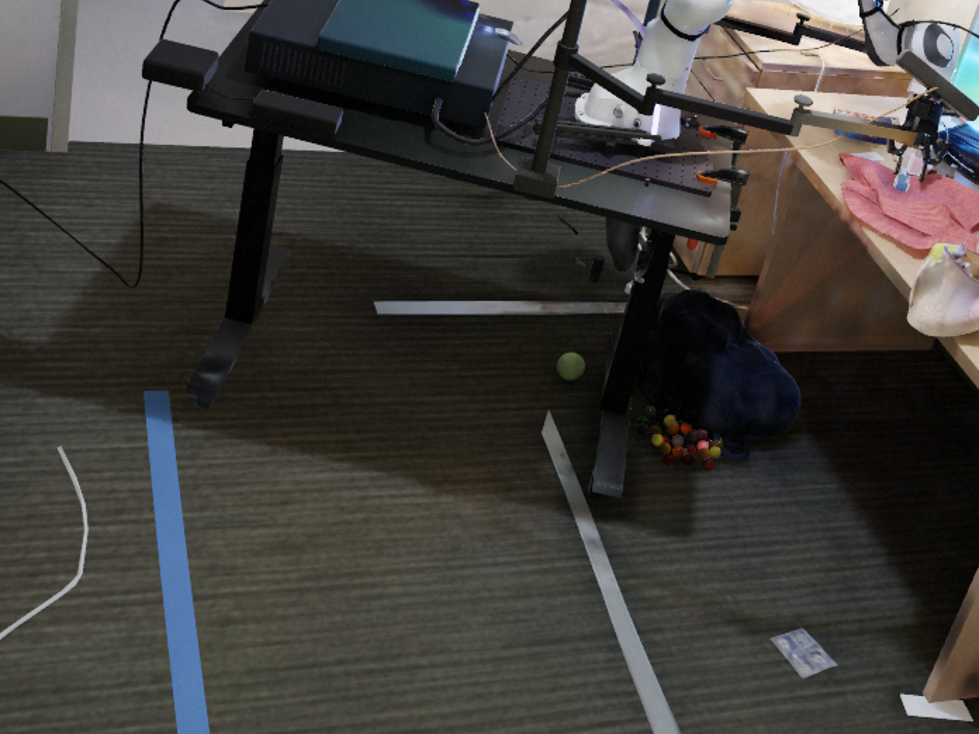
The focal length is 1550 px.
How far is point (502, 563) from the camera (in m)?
3.146
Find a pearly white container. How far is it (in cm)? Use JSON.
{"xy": [945, 283], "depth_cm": 285.3}
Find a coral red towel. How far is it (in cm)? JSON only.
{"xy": [872, 189], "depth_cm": 325.3}
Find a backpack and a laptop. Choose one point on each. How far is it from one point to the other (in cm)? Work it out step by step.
Backpack: at (763, 398), depth ~ 364.9 cm
Laptop: at (383, 37), depth ~ 302.4 cm
Offset across the image ~ 111.6 cm
Depth offset = 364.9 - 302.4 = 62.5 cm
Distance = sqrt(offset across the image**2 + depth offset**2) = sqrt(111.6**2 + 62.5**2) = 127.9 cm
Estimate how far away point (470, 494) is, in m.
3.303
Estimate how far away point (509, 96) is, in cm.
323.8
